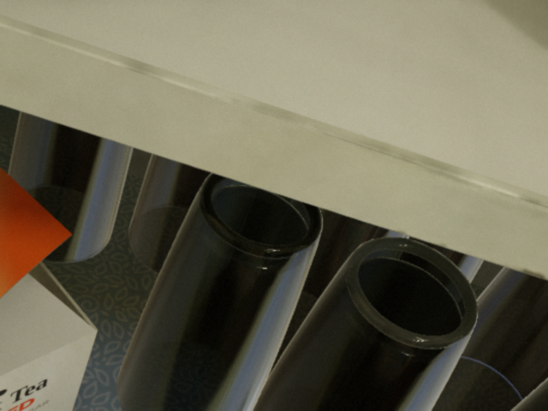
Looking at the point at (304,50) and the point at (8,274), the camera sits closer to the point at (304,50).
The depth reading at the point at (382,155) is 216 mm.
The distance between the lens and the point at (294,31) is 242 mm.
